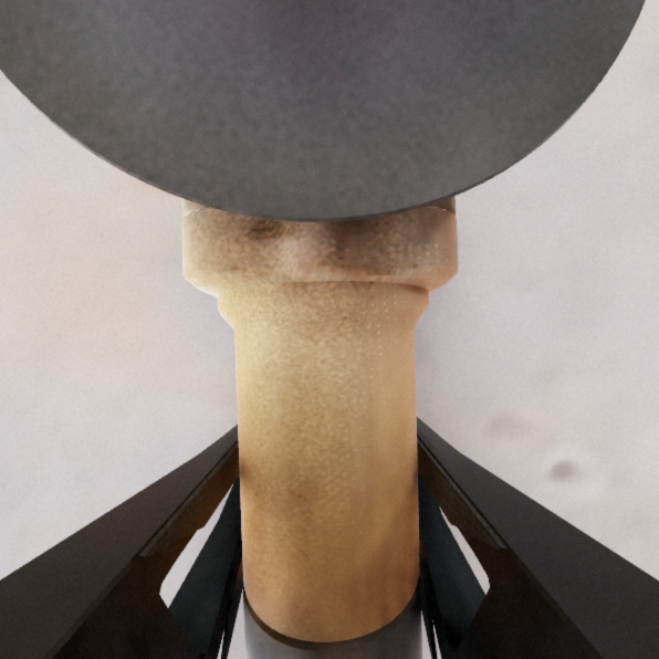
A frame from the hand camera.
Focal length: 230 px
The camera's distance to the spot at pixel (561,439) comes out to 11.2cm.
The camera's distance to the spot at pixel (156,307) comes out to 13.0cm.
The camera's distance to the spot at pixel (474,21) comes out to 3.0cm.
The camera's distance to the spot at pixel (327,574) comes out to 5.3cm.
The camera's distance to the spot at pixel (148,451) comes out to 12.9cm.
